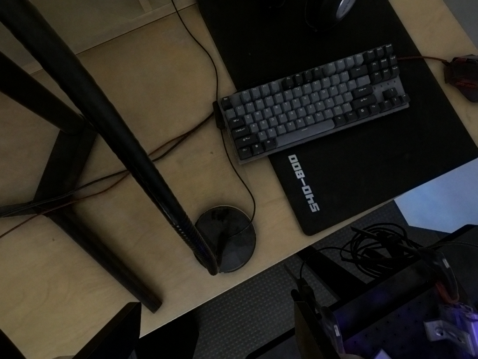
Tool tip up/down in camera frame to the black monitor at [66, 154] ... up
lateral correction for the red mouse cable at [86, 197] ... left
the red mouse cable at [86, 197] approach depth from fingertips (cm) ... 18.8
